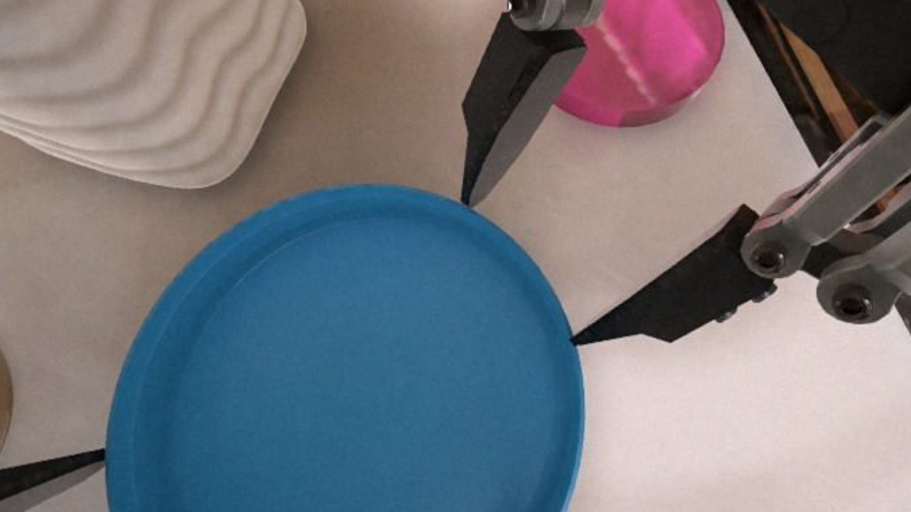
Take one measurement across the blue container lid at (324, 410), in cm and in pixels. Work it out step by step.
Actual size ≈ 13.7 cm
Edge pixels: (111, 410), (584, 410)
Size in the image = 584 - 111 = 473 px
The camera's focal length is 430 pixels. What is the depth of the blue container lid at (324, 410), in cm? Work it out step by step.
Distance from the camera = focal length * actual size / size in the image = 430 * 13.7 / 473 = 12.5 cm
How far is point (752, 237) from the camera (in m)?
0.075
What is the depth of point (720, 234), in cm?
8.2
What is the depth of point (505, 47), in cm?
9.6
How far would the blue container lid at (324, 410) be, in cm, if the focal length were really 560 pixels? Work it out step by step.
Distance from the camera = focal length * actual size / size in the image = 560 * 13.7 / 473 = 16.2 cm
